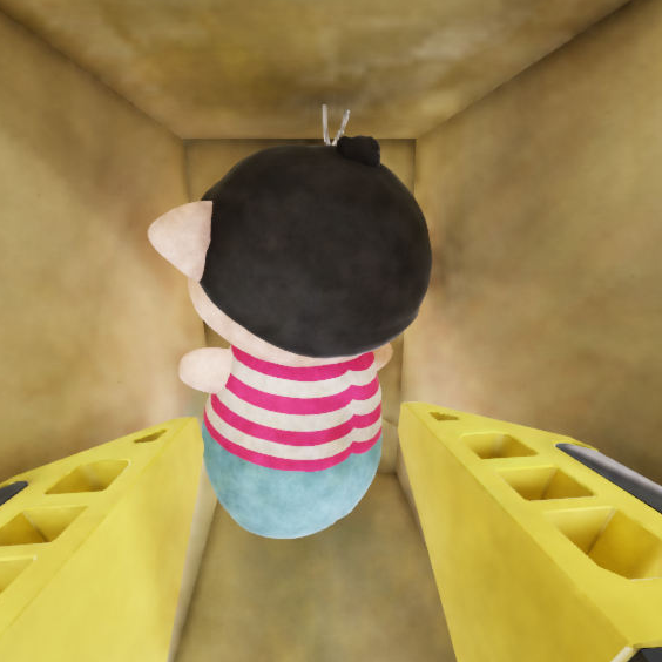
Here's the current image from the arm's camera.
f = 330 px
How far off is the plush doll at (259, 244) from the spot at (252, 143)?
Answer:
105mm or so.
Less than 220mm between the lens and the plush doll at (259, 244)?
Answer:
yep
Distance of the spot at (6, 235) from the lens?
Answer:
That's 62mm.
